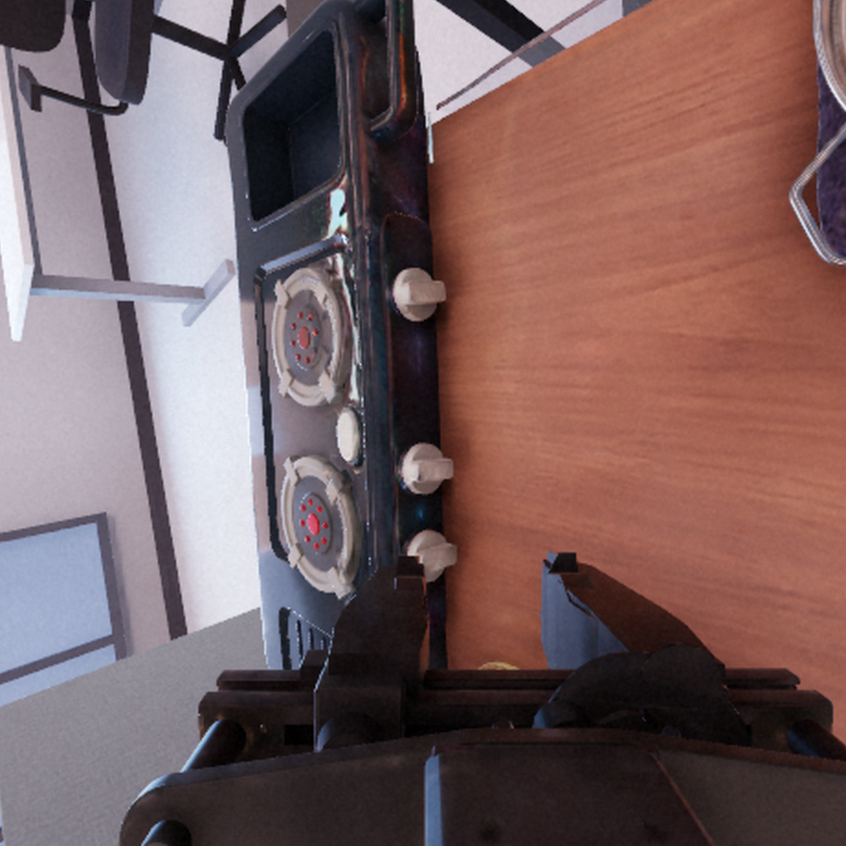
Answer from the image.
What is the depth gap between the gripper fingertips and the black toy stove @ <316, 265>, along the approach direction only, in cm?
Something like 15.7cm.
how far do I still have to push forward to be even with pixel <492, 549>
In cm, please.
Approx. 13.3cm.
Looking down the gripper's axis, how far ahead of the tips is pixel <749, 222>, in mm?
Roughly 39mm.
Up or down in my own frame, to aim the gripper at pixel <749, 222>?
Move up.
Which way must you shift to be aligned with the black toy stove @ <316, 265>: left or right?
left
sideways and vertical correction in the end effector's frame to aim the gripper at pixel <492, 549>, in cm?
Go 2.1cm right and 2.5cm down.
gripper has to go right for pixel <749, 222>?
yes
